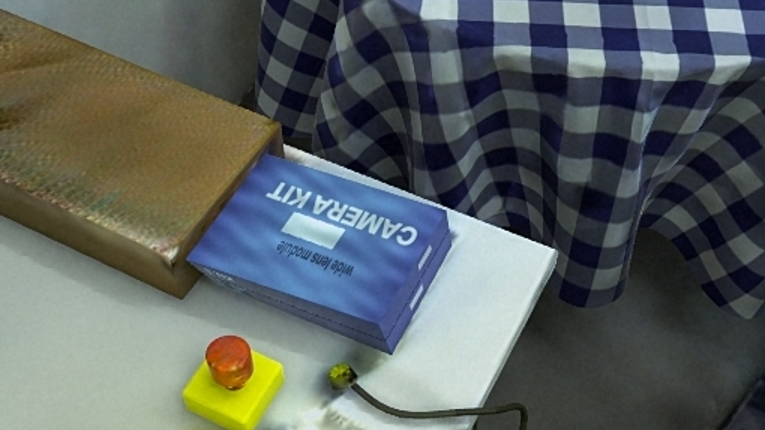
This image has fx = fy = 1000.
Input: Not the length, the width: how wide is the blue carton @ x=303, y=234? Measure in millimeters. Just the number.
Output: 204
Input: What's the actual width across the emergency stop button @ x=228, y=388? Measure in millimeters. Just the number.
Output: 73
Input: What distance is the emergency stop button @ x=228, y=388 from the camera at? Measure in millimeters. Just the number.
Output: 906
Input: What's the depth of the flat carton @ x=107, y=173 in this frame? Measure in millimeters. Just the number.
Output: 983
